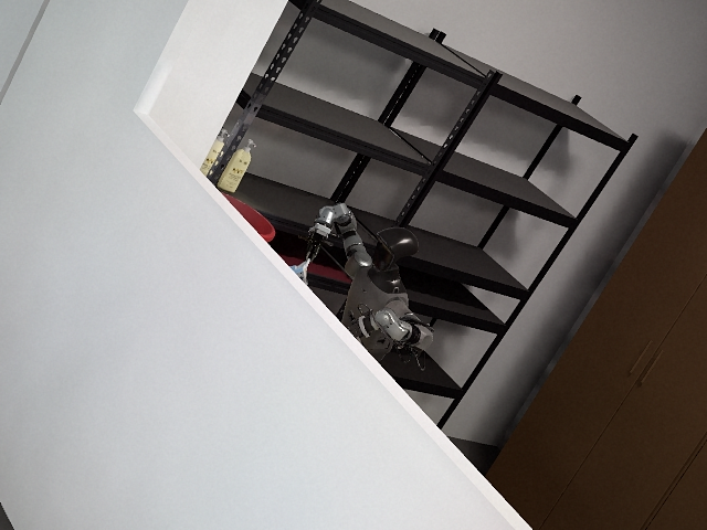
camera depth of the spot at pixel 341,128 (metres):
5.0
the spot at pixel 263,146 camera depth (metres):
5.4
depth to the black metal shelf rack at 305,108 (metres):
4.9
true distance the spot at pixel 656,460 to the lotion bottle at 242,163 (metres):
2.1
the lotion bottle at 242,163 depth from viewpoint (metres):
4.9
depth of the spot at pixel 493,331 (metres):
5.9
the spot at pixel 656,460 z-depth (metres):
5.6
camera-to-spot at pixel 359,55 distance (metres):
5.4
